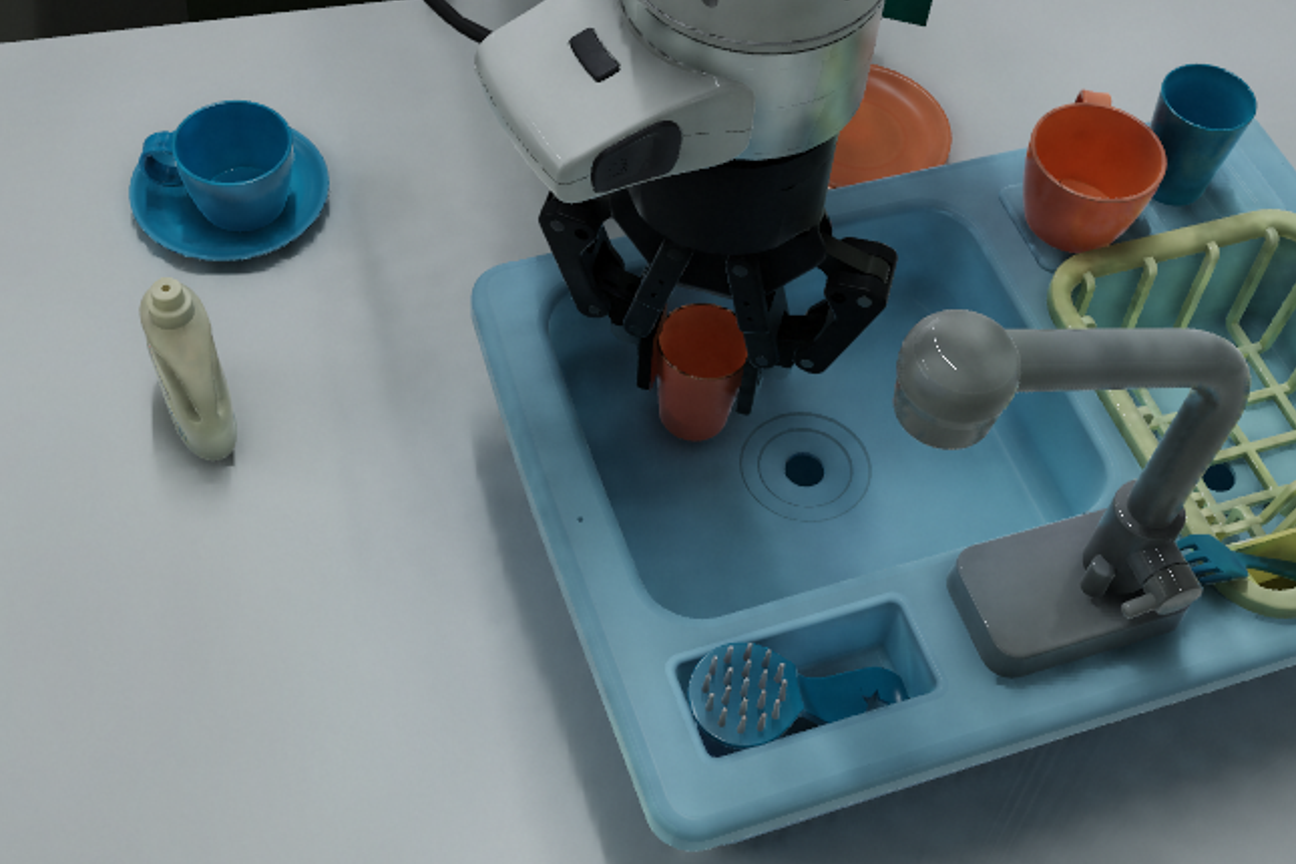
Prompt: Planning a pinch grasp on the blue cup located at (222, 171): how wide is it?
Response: 6 centimetres.

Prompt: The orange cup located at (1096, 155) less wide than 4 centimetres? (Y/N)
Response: N.

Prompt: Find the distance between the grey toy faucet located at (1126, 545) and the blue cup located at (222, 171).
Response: 50 centimetres.

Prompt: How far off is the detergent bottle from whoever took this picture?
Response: 70 centimetres.

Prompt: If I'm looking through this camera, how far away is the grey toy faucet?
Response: 59 centimetres.

